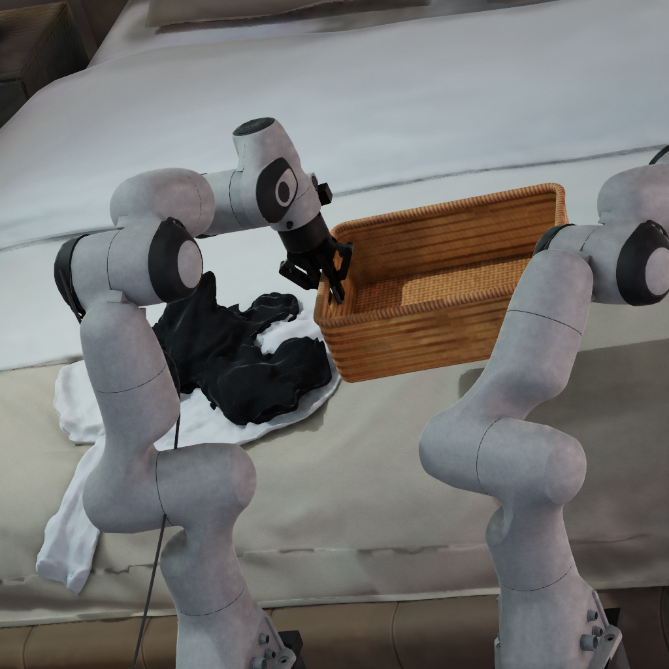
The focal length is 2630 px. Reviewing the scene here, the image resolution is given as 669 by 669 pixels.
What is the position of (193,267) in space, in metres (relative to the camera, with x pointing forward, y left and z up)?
(3.645, 0.196, 0.093)

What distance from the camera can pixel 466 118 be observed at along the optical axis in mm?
5073

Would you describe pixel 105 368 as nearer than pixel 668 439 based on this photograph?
Yes

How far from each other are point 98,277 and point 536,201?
0.90 meters

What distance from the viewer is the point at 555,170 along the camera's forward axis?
193.03 inches

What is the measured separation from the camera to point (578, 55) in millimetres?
5143

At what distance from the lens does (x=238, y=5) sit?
5842 millimetres

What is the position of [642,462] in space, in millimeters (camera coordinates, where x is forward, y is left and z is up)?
(4175, -490, -204)

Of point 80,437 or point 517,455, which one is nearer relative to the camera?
point 517,455

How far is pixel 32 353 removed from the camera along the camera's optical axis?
4.85 meters

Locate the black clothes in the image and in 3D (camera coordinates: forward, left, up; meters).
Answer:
(221, 374), at (4.509, 0.193, -0.068)

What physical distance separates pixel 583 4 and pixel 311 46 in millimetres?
582

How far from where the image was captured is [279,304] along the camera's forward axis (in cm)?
471.1

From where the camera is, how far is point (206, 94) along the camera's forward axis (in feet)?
17.84

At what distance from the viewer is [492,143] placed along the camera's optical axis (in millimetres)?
4995

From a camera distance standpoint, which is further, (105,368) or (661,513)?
(661,513)

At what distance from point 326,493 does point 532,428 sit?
2.785ft

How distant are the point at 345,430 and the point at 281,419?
0.403ft
